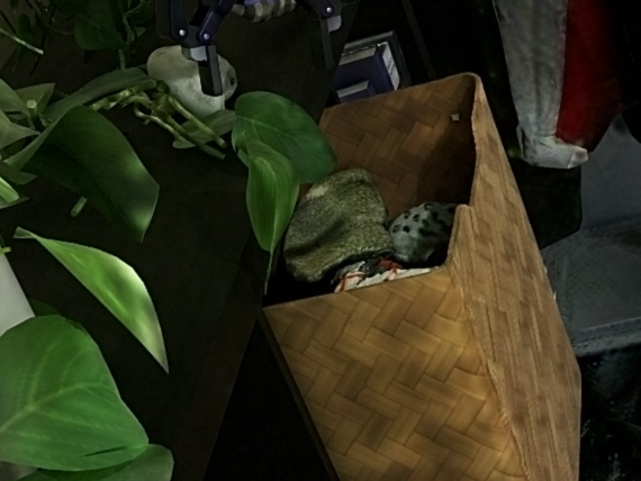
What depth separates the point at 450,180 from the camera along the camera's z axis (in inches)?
53.80

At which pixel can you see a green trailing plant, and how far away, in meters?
[87, 159], 1.015 meters

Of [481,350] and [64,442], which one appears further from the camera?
[481,350]

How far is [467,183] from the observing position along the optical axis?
1327 mm

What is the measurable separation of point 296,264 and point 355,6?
0.319 meters

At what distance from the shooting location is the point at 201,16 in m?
1.100

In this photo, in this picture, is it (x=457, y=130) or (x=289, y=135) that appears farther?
(x=457, y=130)

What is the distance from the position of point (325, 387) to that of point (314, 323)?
5.6 cm

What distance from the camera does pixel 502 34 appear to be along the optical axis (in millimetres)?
2189

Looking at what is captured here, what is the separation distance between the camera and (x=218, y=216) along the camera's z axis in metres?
1.130

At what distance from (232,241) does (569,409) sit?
1.329 feet

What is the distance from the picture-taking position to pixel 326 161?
1.209 m

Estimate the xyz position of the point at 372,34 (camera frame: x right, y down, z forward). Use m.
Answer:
(0.058, -0.230, 1.713)

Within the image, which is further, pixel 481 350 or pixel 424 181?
pixel 424 181

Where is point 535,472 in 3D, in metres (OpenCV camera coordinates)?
(0.163, 0.175, 1.165)

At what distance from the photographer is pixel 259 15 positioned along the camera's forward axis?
4.612 ft

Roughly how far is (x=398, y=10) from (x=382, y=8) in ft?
0.057

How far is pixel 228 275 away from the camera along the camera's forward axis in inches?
41.20
